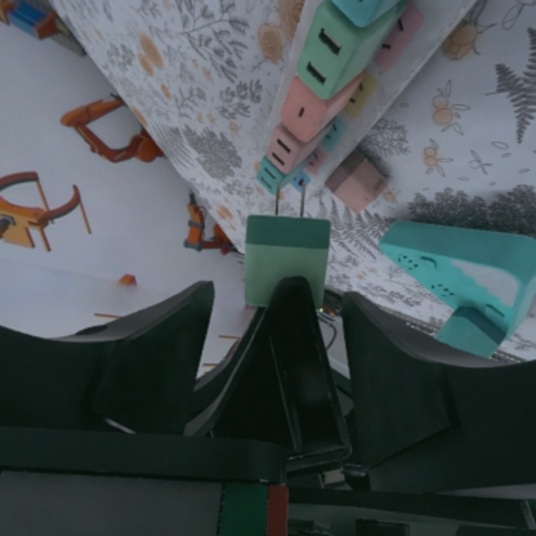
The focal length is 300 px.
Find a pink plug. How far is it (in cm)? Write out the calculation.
Position in the image: (357, 174)
Edges: (338, 165), (374, 200)
Apparent span = sqrt((374 - 338)^2 + (200 - 165)^2) = 50 px
Real span ≈ 4.5 cm
Depth = focal length * real span / apparent span = 300 * 4.5 / 50 = 27.0 cm
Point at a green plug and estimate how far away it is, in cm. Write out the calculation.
Position in the image: (267, 245)
Edges: (244, 243), (329, 247)
Apparent span = sqrt((329 - 244)^2 + (247 - 243)^2) = 85 px
Real span ≈ 4.1 cm
Depth = focal length * real span / apparent span = 300 * 4.1 / 85 = 14.5 cm
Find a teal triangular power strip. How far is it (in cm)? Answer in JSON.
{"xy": [478, 263], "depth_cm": 22.1}
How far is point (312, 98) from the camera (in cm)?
17.9
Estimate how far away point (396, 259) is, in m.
0.313
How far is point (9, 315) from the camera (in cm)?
62.1
